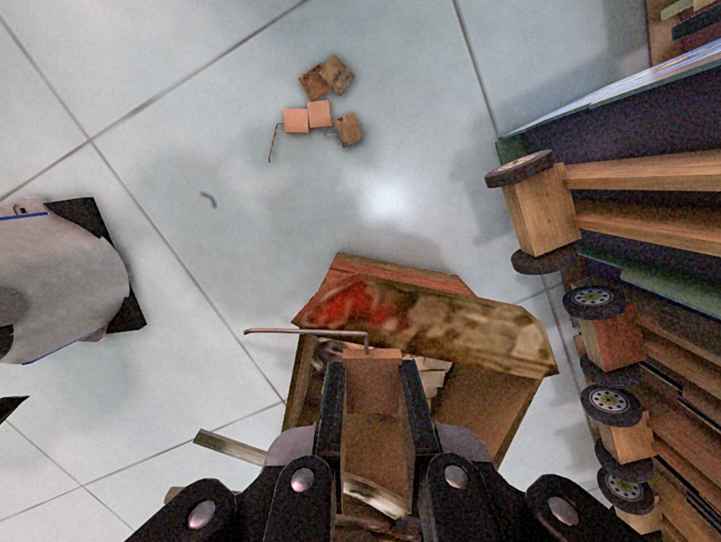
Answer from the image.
Q: Tell me which of point (167, 317) and point (352, 160) sits nearer to the lens.
A: point (352, 160)
Q: What's nearer the camera in this picture, the brown square tile seen at (337, 82) or point (640, 498)?
A: brown square tile seen at (337, 82)
Q: What distance separates point (606, 272) from the camera, in centimeters?
A: 29.8
Q: So how far away from us is point (437, 439) in this picture, in centimeters?
A: 7.6
Q: What is the range offset of point (15, 195) behind point (464, 305), in centimeters?
A: 15.5
